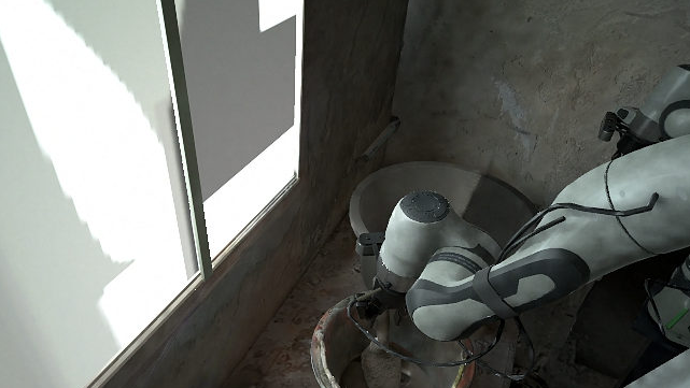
Query: Is the distance from the camera to the point at (x=614, y=121) smaller than the distance from the camera to the point at (x=461, y=242)?
Result: no
Query: How far into the scene is the wall pipe near (x=364, y=160), counting from the camera? Tell me briefly.
Result: About 1.445m.
Query: Find the distance between the point at (x=374, y=301) and the camera. Tell me briefly.
Result: Estimated at 0.880m.
Query: In this picture, how far from the camera is the point at (x=435, y=311)? Answer in a sentence.
Result: I'd estimate 0.645m.
Query: If I drew a straight line from the point at (x=441, y=356) to the wall pipe near (x=364, y=160), how long would it be? Answer in a sentence.
Result: That's roughly 0.650m.
Query: Of the point at (x=386, y=385) and the point at (x=409, y=306), which one is farther from the camera? Answer in a sentence.
Result: The point at (x=386, y=385) is farther.
